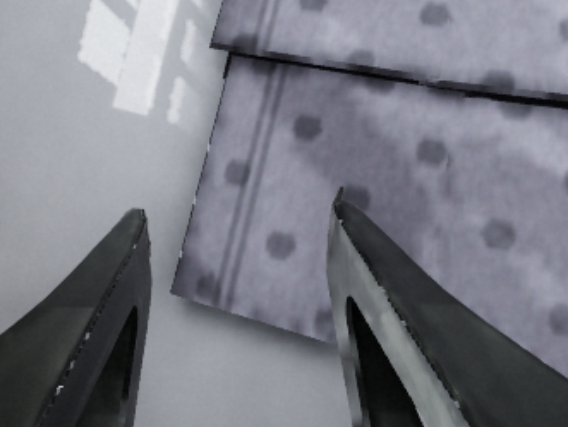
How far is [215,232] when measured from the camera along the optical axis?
0.476 ft

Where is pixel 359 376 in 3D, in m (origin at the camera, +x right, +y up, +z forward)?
(0.012, -0.027, 0.087)

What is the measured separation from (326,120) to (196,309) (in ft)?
0.237

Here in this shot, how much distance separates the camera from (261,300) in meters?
0.142

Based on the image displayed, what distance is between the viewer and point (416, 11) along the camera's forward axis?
5.46 inches

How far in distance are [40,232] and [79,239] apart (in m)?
0.016

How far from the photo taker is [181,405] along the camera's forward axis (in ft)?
0.502

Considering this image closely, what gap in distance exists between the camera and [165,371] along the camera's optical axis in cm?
15.4

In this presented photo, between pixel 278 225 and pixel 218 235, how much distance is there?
0.061 feet

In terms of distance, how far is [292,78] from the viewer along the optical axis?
0.475ft

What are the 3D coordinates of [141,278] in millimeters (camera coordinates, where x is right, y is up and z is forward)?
(-27, -12, 87)

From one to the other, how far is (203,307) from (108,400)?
0.234 feet

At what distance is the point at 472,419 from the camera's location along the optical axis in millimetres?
50

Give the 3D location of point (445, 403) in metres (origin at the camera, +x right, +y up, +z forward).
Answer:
(0.016, -0.019, 0.054)

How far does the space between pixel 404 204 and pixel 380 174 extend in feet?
0.035

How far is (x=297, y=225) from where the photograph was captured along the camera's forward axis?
142 mm

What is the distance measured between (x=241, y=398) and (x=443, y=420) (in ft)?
0.349

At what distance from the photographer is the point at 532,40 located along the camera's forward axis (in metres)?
0.134
